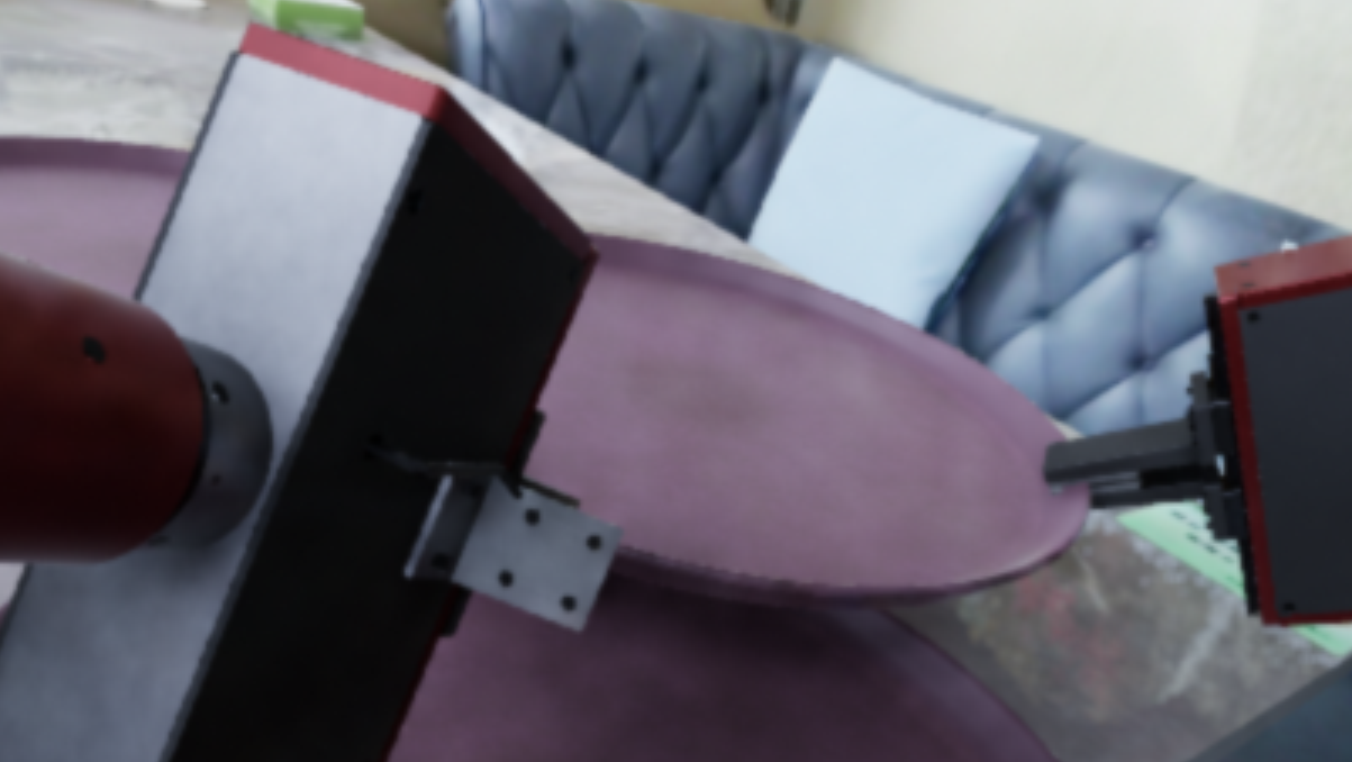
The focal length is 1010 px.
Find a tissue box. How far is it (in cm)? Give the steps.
Location: (281, 11)
Edge pixels: (249, 1), (363, 20)
Span in the image = sqrt((363 - 249)**2 + (20 - 1)**2) = 116 px
Real span ~ 14.3 cm
Depth = focal length * real span / span in the image = 1010 * 14.3 / 116 = 124.5 cm
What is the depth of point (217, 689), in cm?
17.8
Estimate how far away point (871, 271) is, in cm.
149.4
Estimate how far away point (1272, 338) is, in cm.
37.5
